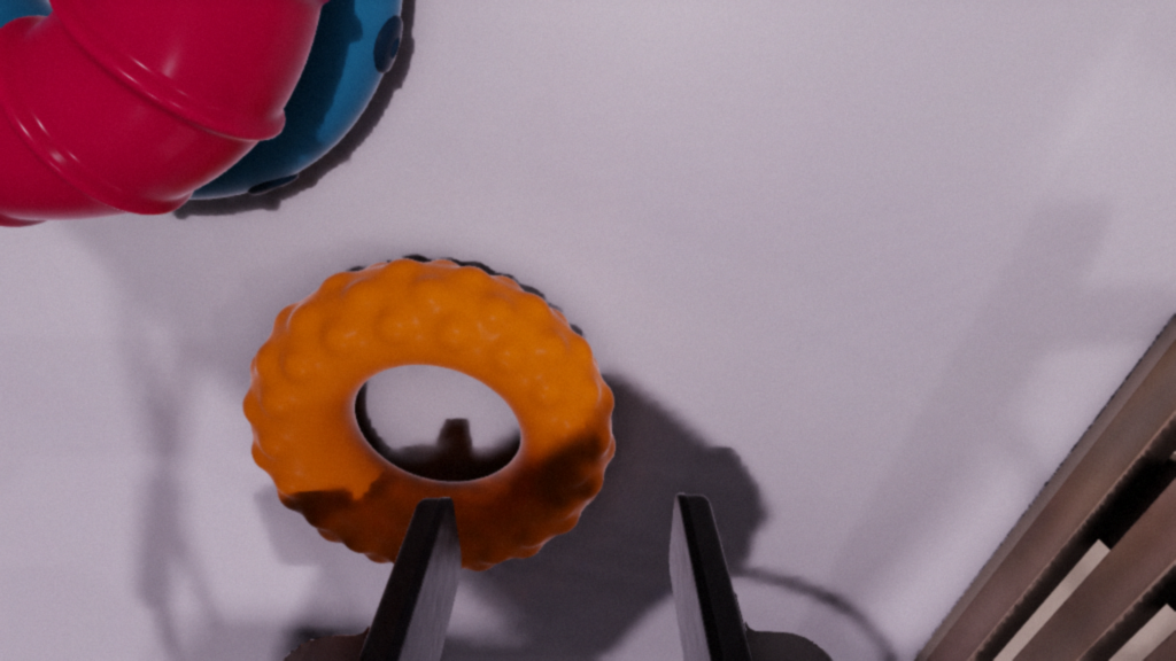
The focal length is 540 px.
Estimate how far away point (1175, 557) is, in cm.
12.7
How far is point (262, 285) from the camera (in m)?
0.132
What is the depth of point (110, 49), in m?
0.062
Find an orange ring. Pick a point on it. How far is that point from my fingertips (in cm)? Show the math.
Where the fingertips would meet: at (564, 522), depth ≈ 11.4 cm
Orange ring: at (379, 301), depth ≈ 11.0 cm
Forward = object depth − fingertip depth = 11.0 − 11.4 = -0.4 cm
Right of the fingertips ≈ -3.7 cm
Down from the fingertips ≈ -4.6 cm
Distance = √(forward² + right² + down²) = √((-0.4)² + (-3.7)² + (-4.6)²) = 5.9 cm
